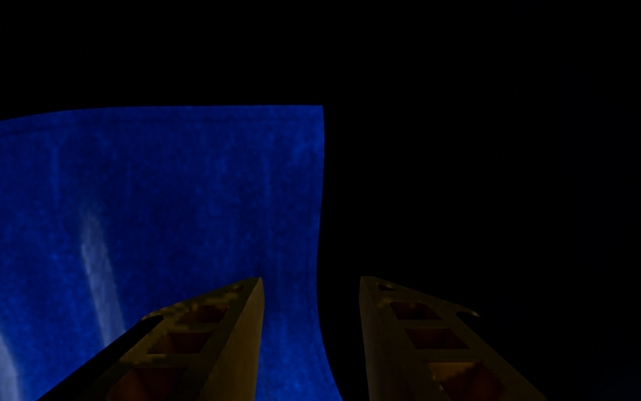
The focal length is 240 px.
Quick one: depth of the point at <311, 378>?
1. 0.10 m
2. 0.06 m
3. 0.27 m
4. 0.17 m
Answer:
1
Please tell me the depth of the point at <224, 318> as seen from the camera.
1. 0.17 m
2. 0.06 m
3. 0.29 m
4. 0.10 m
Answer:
2
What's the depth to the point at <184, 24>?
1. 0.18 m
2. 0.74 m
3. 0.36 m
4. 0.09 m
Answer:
4
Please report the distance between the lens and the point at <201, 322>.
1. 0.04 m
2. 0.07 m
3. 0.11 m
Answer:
2
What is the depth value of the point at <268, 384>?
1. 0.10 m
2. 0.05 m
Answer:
1
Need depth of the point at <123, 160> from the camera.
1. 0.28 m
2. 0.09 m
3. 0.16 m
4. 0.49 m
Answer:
2
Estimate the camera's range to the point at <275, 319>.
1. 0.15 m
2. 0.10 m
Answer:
2
